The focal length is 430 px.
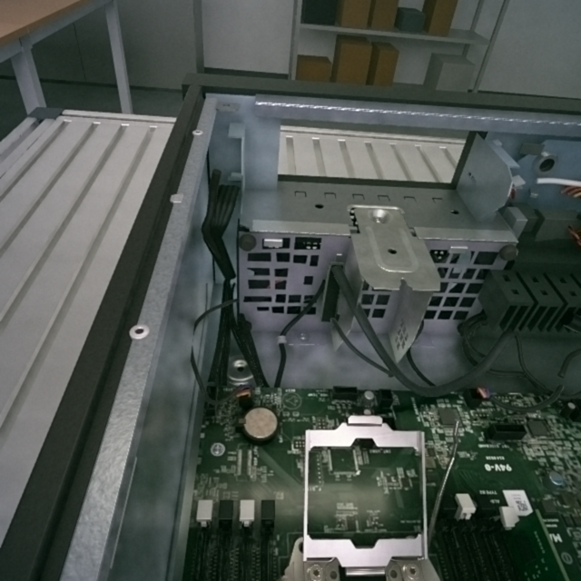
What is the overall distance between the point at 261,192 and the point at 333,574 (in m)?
0.236

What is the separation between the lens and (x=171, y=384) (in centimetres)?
19.2

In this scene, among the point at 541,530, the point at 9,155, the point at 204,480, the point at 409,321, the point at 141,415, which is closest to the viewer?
the point at 141,415

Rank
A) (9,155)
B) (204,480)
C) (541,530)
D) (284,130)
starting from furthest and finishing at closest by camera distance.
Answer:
(284,130)
(9,155)
(204,480)
(541,530)

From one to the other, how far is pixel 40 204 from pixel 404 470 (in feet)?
1.440

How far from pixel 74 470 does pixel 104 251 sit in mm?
355

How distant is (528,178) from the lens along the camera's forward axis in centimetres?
30.7

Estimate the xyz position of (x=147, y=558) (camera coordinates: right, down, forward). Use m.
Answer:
(-0.052, 0.098, 0.156)

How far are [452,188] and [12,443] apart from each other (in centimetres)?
35.7

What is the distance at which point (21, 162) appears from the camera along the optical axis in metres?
0.519

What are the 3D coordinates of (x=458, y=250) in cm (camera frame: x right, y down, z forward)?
(11.2, -2.7, 28.6)

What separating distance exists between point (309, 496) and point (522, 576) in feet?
0.358

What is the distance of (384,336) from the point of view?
1.122ft

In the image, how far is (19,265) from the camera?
384mm

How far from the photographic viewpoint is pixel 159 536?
0.176 meters

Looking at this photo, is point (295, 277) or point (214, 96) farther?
point (295, 277)

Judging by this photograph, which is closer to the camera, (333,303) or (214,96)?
(214,96)

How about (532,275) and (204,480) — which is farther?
(532,275)

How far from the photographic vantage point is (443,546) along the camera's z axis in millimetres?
218

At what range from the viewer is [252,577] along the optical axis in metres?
0.204

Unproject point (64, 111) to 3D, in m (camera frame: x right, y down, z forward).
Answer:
(-0.339, -0.268, 0.641)

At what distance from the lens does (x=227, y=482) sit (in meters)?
0.236

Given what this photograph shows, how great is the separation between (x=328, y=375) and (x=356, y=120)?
17.4 cm
